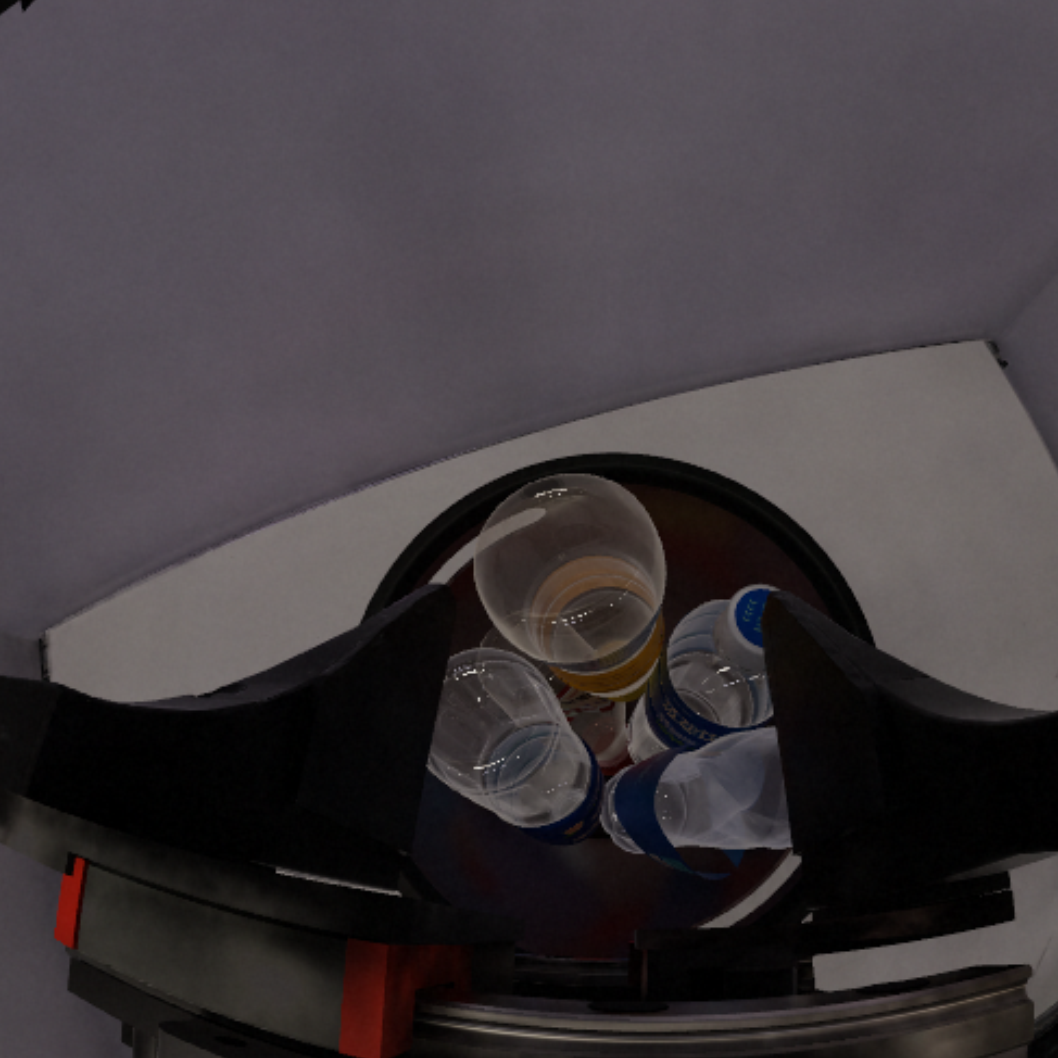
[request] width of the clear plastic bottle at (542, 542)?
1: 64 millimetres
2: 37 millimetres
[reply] 1
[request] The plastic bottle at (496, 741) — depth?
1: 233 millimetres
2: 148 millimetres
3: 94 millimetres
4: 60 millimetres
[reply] 1
